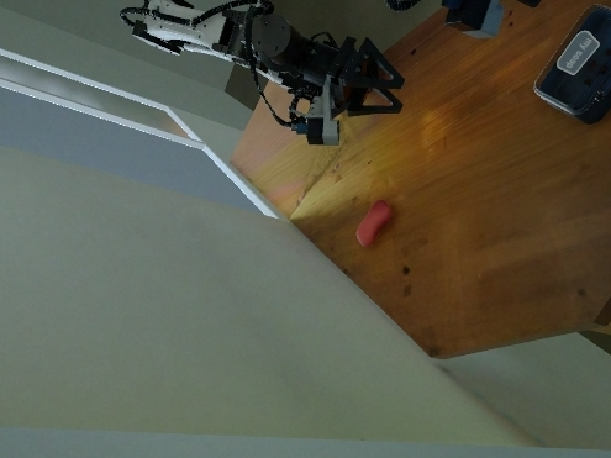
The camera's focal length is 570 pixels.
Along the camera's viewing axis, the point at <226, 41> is 89.1cm out.
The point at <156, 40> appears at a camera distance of 100.0cm.
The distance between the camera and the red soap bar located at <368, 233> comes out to 101.2cm.
